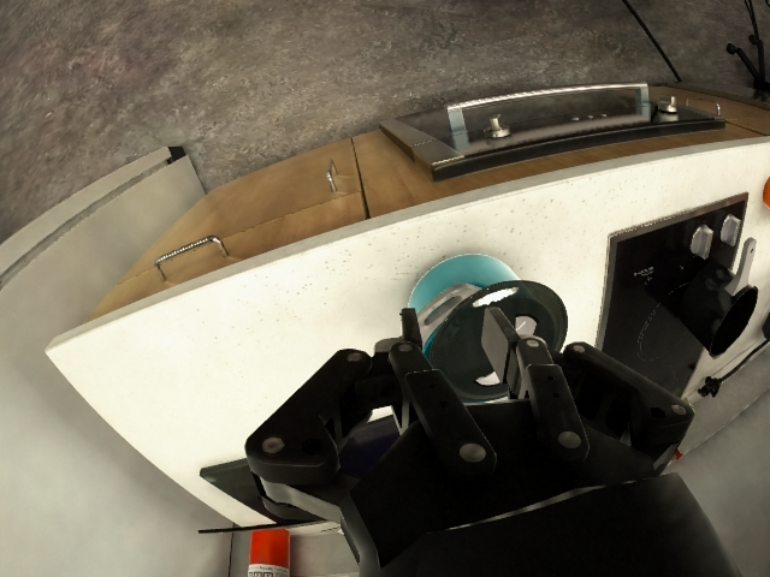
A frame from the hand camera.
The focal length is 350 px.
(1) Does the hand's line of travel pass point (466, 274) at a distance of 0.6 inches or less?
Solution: no
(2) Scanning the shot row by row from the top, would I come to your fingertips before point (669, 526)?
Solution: Yes.
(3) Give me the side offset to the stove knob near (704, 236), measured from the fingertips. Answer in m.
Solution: I'd say 0.363 meters right.
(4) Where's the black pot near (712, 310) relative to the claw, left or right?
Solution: Easy: right.
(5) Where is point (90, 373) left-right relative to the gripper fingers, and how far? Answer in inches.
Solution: 16.0 inches left to line up with point (90, 373).
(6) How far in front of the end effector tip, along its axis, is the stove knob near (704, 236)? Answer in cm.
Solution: 14.9 centimeters more.
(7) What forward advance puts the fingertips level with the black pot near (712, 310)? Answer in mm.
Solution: Roughly 123 millimeters.
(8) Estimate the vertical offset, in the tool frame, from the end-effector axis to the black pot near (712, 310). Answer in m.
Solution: You'd move 0.056 meters down.
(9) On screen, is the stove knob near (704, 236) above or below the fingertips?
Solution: The stove knob near (704, 236) appears above the fingertips in the 2D image.
